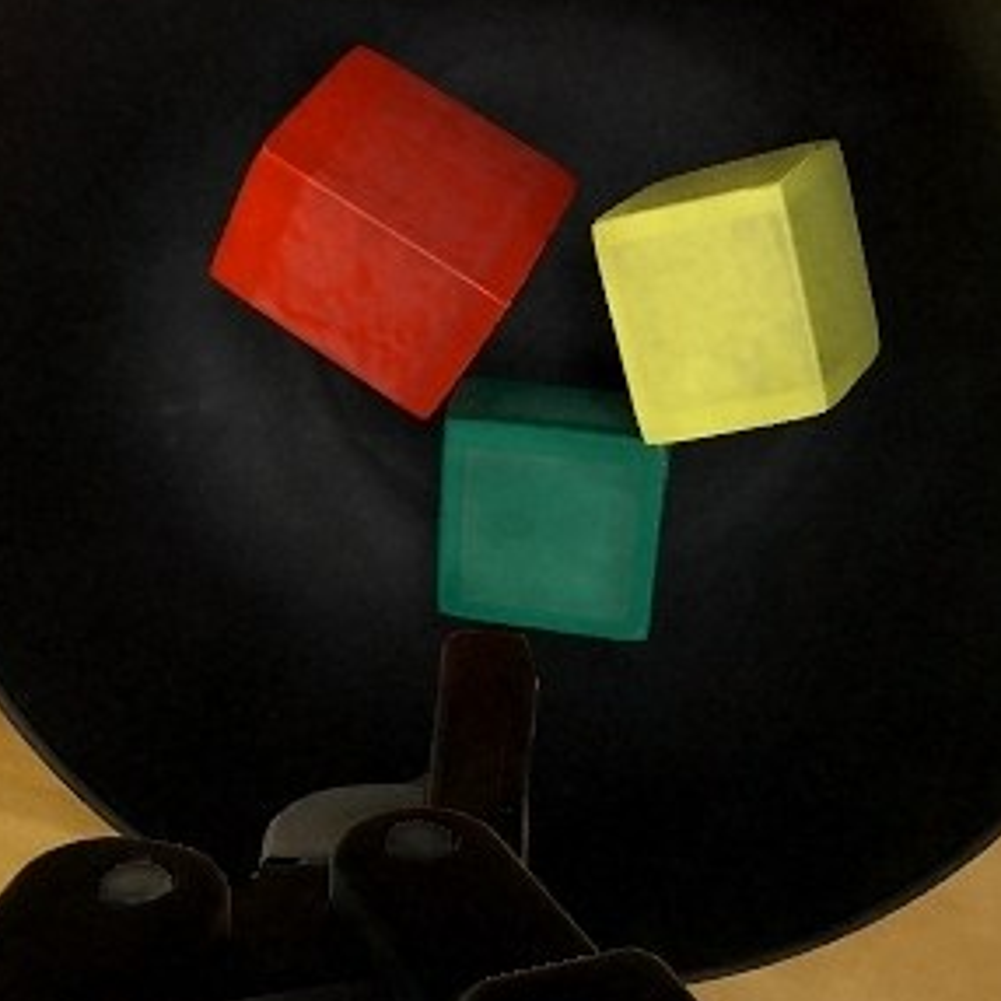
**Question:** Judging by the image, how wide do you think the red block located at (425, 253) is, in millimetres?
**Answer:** I'd put it at 39 mm.

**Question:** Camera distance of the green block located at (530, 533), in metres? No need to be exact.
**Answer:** Depth: 0.27 m.

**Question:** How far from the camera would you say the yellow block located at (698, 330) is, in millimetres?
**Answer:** Depth: 249 mm.

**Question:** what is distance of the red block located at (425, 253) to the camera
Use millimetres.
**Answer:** Looks like 240 mm.

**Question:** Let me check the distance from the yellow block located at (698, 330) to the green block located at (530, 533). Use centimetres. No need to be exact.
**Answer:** Roughly 4 cm.

